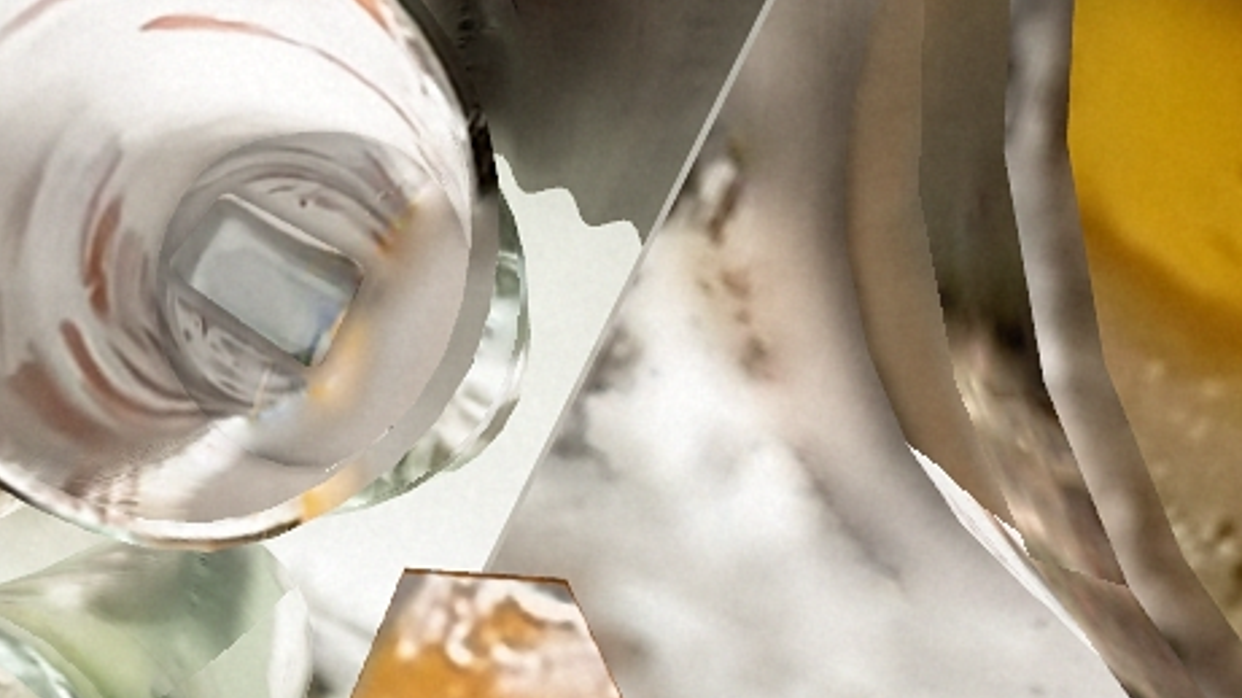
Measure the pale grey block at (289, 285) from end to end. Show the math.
True span: about 11.0 cm
Edge pixels: (196, 223), (341, 320)
Span in the image = sqrt((341 - 196)^2 + (320 - 223)^2) = 174 px
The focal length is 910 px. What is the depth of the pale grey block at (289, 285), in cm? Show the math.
Depth = focal length * true span / span in the image = 910 * 11.0 / 174 = 57.5 cm
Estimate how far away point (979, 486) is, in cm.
10.6
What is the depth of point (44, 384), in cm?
45.3
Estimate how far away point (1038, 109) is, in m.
0.071
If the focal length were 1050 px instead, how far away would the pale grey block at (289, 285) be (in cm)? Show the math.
Depth = focal length * true span / span in the image = 1050 * 11.0 / 174 = 66.4 cm
